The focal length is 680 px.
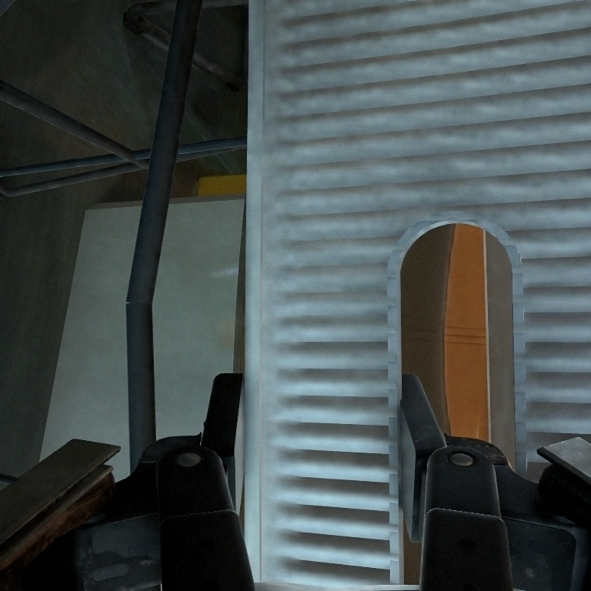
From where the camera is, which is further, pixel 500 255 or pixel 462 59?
pixel 500 255

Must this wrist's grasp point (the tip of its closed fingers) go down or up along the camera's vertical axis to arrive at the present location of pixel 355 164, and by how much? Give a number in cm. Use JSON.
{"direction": "up", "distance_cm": 5.9}

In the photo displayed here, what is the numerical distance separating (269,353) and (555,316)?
65mm

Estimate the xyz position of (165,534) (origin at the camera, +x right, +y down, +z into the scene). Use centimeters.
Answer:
(-1.9, 3.5, 9.9)

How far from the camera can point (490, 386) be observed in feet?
1.662

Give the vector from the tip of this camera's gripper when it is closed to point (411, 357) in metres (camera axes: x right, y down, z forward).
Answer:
(0.063, 0.009, 0.232)

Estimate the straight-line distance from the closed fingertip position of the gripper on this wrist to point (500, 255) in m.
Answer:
0.371

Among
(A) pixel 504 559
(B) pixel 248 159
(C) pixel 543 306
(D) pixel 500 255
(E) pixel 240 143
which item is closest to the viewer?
(A) pixel 504 559

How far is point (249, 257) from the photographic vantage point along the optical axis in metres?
0.167

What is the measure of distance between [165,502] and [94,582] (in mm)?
22

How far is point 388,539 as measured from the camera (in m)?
0.153

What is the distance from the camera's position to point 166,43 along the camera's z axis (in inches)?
54.05

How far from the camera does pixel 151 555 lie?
0.400ft

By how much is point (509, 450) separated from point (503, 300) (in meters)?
0.109

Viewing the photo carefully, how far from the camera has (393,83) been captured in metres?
0.160

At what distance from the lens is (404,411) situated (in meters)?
0.149

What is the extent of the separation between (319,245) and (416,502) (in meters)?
0.061

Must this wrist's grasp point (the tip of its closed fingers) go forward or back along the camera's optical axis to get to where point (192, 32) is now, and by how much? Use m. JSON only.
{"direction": "forward", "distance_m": 0.103}

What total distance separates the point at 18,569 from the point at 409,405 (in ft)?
0.276

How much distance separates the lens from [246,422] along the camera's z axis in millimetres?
164

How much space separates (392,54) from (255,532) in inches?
4.62

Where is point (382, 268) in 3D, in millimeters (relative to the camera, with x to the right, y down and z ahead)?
(20, -6, 156)

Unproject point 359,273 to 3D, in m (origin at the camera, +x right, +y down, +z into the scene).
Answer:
(0.015, -0.005, 0.158)

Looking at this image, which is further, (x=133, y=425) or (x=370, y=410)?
(x=133, y=425)

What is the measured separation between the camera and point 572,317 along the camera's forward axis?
14.3 centimetres

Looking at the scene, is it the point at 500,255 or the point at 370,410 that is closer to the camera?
the point at 370,410

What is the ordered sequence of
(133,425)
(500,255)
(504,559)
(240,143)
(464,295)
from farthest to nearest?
1. (240,143)
2. (464,295)
3. (500,255)
4. (133,425)
5. (504,559)
